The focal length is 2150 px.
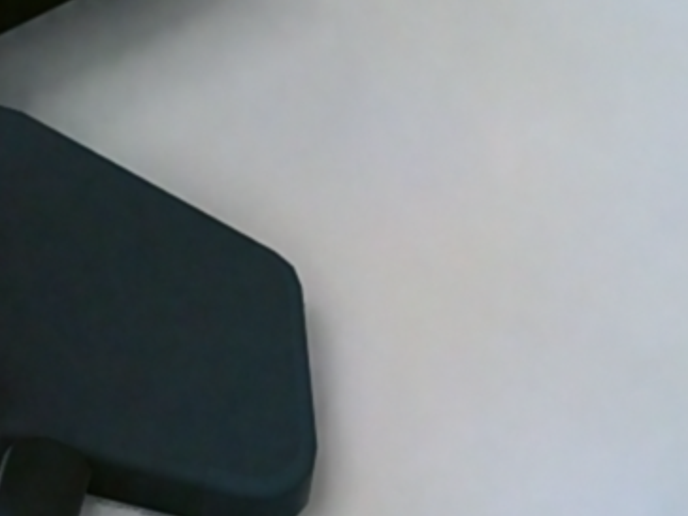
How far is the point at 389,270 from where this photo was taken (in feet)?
1.274

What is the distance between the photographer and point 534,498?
35.7 cm

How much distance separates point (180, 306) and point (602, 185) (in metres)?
0.093

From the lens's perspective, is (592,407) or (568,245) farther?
(568,245)

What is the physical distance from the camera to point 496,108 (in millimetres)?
420

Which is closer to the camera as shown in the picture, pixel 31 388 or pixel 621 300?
pixel 31 388

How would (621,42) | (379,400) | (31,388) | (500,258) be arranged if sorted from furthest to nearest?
1. (621,42)
2. (500,258)
3. (379,400)
4. (31,388)

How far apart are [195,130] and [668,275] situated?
93 mm

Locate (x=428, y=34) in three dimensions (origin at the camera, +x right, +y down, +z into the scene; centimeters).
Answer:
(1.7, -4.5, 43.2)

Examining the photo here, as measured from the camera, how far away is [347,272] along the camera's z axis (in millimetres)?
387

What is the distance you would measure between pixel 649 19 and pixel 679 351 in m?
0.089

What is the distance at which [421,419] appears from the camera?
0.366 meters

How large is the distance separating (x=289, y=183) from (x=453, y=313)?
0.137 feet

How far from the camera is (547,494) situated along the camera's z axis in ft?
1.174

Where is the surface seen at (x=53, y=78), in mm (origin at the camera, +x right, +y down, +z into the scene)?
(-56, -35, 413)

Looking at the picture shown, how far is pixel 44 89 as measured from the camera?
1.348 feet

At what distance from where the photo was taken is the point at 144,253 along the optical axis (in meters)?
0.367

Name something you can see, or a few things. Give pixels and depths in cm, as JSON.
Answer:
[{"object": "black adapter", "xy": [174, 313], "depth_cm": 35.9}]
